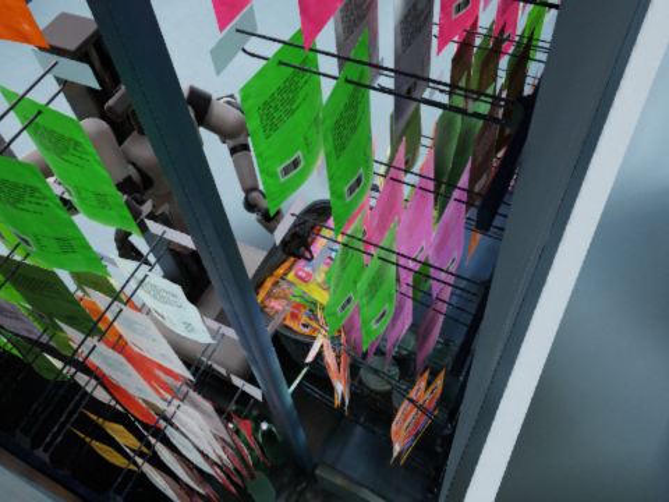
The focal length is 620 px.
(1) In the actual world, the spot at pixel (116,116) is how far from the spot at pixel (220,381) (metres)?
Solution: 1.02 m
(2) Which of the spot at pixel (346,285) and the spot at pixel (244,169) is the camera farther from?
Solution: the spot at pixel (244,169)
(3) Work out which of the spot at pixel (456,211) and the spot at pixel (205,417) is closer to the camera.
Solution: the spot at pixel (456,211)
